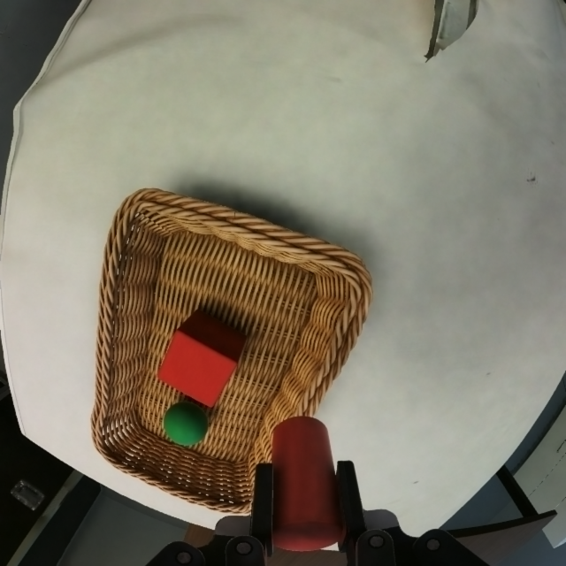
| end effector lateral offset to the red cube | Left by 8 centimetres. |
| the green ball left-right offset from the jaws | Left by 9 centimetres. |
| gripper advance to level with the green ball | 10 centimetres. |
